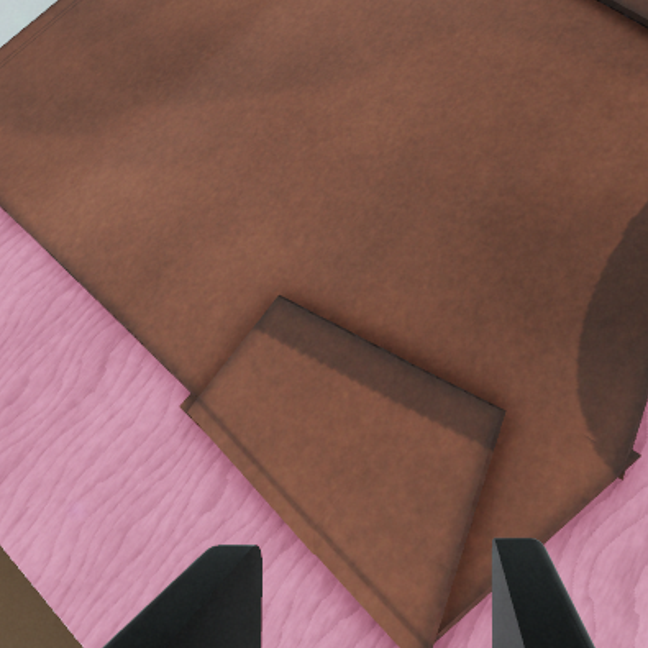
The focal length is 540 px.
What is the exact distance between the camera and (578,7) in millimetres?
228

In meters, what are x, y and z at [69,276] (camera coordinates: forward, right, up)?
(0.279, -0.110, 0.022)

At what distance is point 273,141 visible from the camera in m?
0.262

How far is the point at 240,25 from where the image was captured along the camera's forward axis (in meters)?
0.308

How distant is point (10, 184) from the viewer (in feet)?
1.034

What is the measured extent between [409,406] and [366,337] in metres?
0.034

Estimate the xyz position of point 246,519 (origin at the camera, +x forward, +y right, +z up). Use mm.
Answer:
(198, -23, -67)

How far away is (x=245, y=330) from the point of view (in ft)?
0.736

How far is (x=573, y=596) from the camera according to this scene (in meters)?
0.148

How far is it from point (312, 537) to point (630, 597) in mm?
98

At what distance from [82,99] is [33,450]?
0.191 metres

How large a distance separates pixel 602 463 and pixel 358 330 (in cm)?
9.8

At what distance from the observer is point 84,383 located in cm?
25.0

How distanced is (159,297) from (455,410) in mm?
138

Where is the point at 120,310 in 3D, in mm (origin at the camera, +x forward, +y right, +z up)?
(253, -81, 6)

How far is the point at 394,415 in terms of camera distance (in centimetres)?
18.2

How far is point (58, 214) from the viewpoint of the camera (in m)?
0.293

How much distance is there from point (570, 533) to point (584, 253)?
9.7cm
